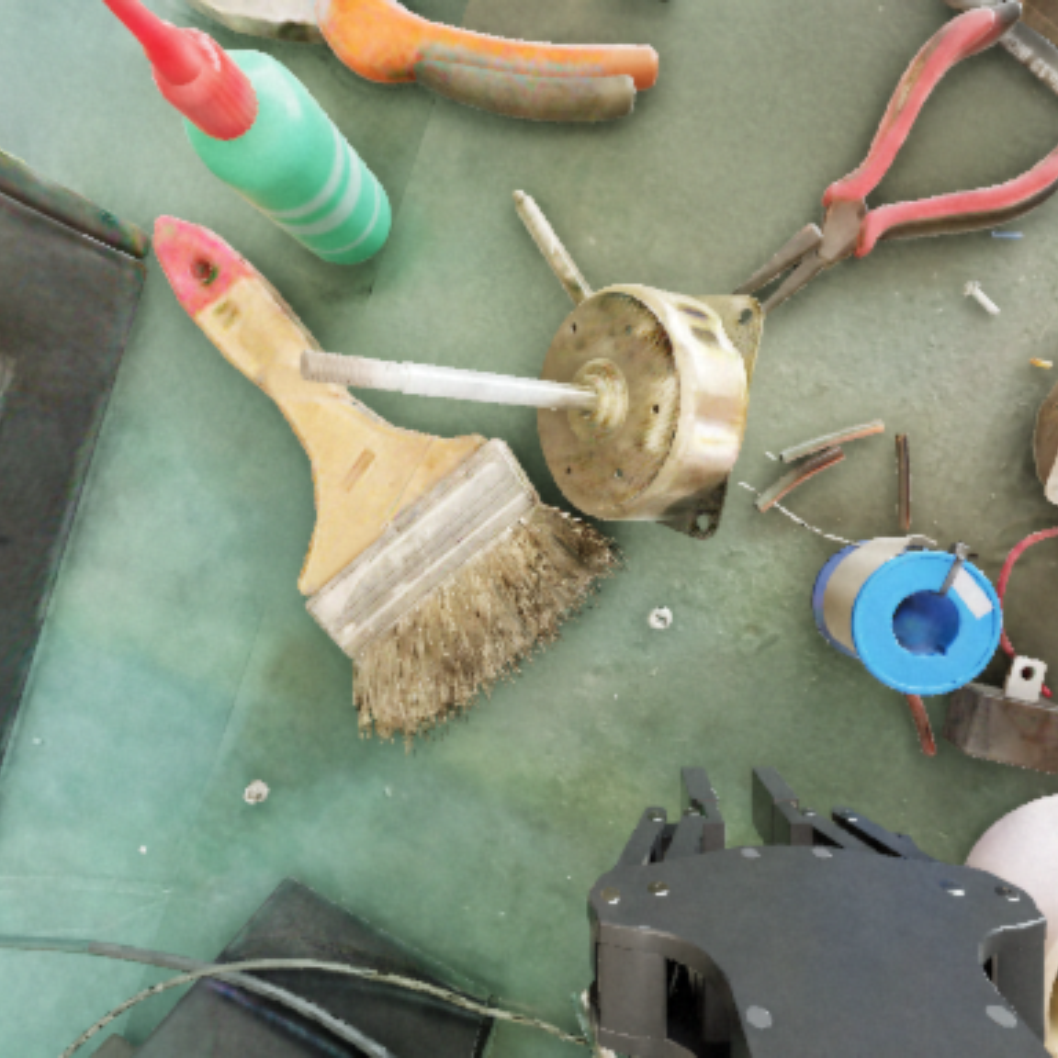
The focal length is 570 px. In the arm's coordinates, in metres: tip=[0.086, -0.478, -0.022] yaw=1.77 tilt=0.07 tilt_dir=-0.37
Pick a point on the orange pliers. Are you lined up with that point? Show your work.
Orange pliers: at (610, 75)
Going straight down, the gripper lands at: (700, 723)
Gap right in the picture: about -0.038 m
Gap up in the picture: about 0.244 m
Picture right, in the arm's axes = (cos(yaw), sin(yaw)) = (cos(1.77), sin(1.77)) = (-0.198, 0.980)
Picture up, in the arm's axes = (-sin(yaw), cos(yaw)) = (-0.980, -0.198)
Move = gap right * picture right + gap up * picture up = -0.038 * (-0.198, 0.980) + 0.244 * (-0.980, -0.198) = (-0.232, -0.086) m
Goal = tip + move = (0.086, -0.478) + (-0.232, -0.086) = (-0.146, -0.564) m
Distance to move = sqrt((-0.232)^2 + (-0.086)^2) = 0.247 m
Lined up (within 0.02 m)? 0.247 >= 0.02, so no
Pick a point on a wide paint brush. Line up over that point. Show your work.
Wide paint brush: at (406, 530)
Going straight down, the gripper lands at: (700, 723)
Gap right in the picture: about -0.114 m
Gap up in the picture: about 0.081 m
Picture right, in the arm's axes = (cos(yaw), sin(yaw)) = (cos(1.77), sin(1.77)) = (-0.198, 0.980)
Picture up, in the arm's axes = (-sin(yaw), cos(yaw)) = (-0.980, -0.198)
Move = gap right * picture right + gap up * picture up = -0.114 * (-0.198, 0.980) + 0.081 * (-0.980, -0.198) = (-0.057, -0.128) m
Goal = tip + move = (0.086, -0.478) + (-0.057, -0.128) = (0.029, -0.606) m
Distance to move = sqrt((-0.057)^2 + (-0.128)^2) = 0.140 m
Lined up before moving (within 0.02 m)? 0.140 >= 0.02, so no
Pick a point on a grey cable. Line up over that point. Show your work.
Grey cable: at (183, 965)
Going straight down, the gripper lands at: (700, 723)
Gap right in the picture: about -0.184 m
Gap up in the picture: about -0.067 m
Picture right, in the arm's axes = (cos(yaw), sin(yaw)) = (cos(1.77), sin(1.77)) = (-0.198, 0.980)
Picture up, in the arm's axes = (-sin(yaw), cos(yaw)) = (-0.980, -0.198)
Move = gap right * picture right + gap up * picture up = -0.184 * (-0.198, 0.980) + (-0.067) * (-0.980, -0.198) = (0.102, -0.167) m
Goal = tip + move = (0.086, -0.478) + (0.102, -0.167) = (0.188, -0.645) m
Distance to move = sqrt(0.102^2 + (-0.167)^2) = 0.196 m
Lined up before moving (within 0.02 m)? 0.196 >= 0.02, so no
